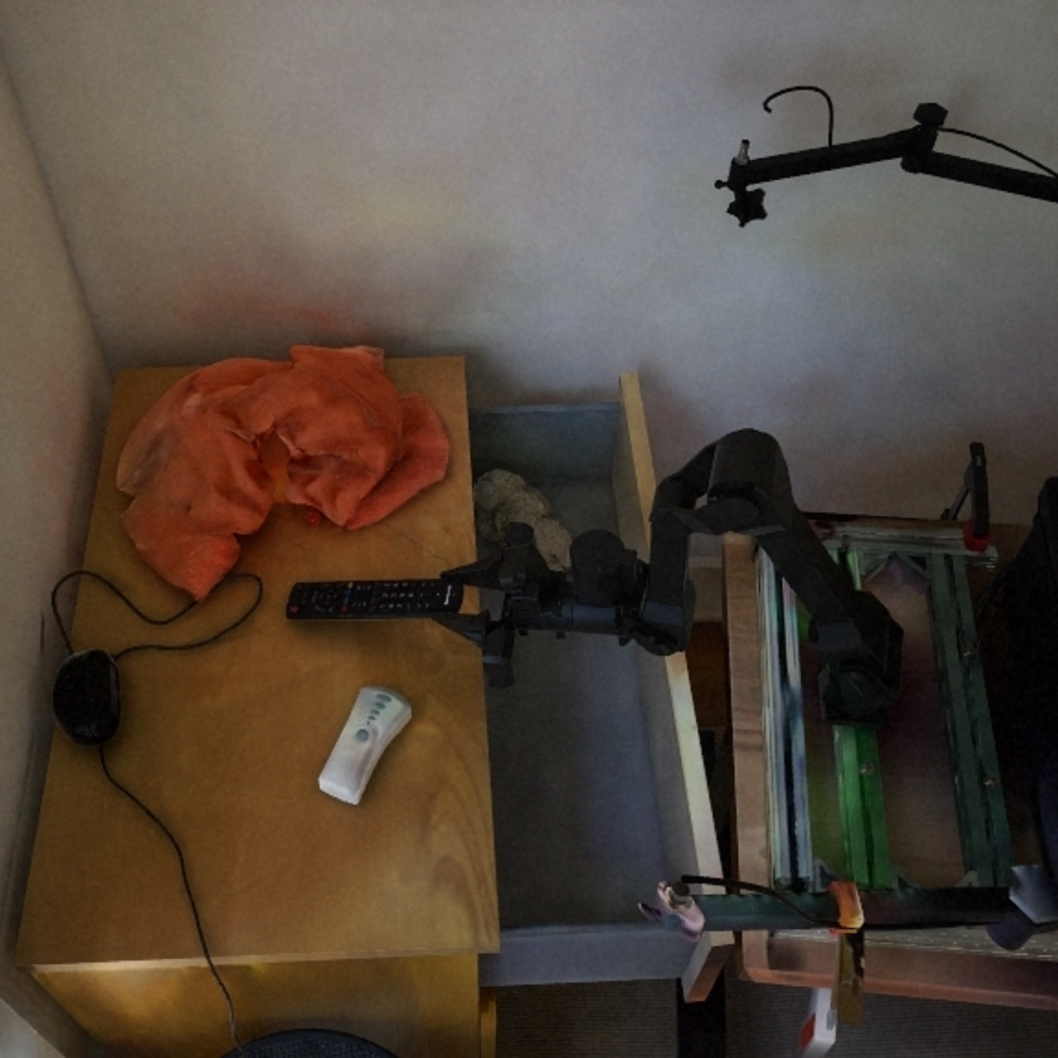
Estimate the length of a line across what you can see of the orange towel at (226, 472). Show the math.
Real size ≈ 37.8 cm
Endpoints: (123, 520), (398, 395)
Size in pixels = √((398 − 123)² + (520 − 395)²) = 302 px
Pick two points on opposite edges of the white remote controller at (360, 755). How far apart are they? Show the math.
Real size ≈ 12.9 cm
Endpoints: (341, 798), (391, 690)
Size in pixels = √((391 − 341)² + (798 − 690)²) = 119 px
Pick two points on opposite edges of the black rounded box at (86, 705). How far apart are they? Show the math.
Real size ≈ 10.7 cm
Endpoints: (86, 650), (86, 745)
Size in pixels = 745 − 650 = 95 px
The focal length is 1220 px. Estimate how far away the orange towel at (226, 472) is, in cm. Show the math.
Depth = focal length × real size / size in pixels = 1220 × 37.8 / 302 = 152.7 cm
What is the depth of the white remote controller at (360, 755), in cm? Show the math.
Depth = focal length × real size / size in pixels = 1220 × 12.9 / 119 = 132.3 cm
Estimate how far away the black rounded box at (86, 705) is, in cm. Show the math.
Depth = focal length × real size / size in pixels = 1220 × 10.7 / 95 = 137.4 cm
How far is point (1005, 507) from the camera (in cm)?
208.4
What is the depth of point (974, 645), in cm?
135.6
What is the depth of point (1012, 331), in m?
1.746
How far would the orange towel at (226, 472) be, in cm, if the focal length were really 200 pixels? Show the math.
Depth = focal length × real size / size in pixels = 200 × 37.8 / 302 = 25.0 cm
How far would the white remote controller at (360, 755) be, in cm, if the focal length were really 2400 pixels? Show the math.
Depth = focal length × real size / size in pixels = 2400 × 12.9 / 119 = 260.2 cm
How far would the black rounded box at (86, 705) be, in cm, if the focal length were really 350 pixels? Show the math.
Depth = focal length × real size / size in pixels = 350 × 10.7 / 95 = 39.4 cm
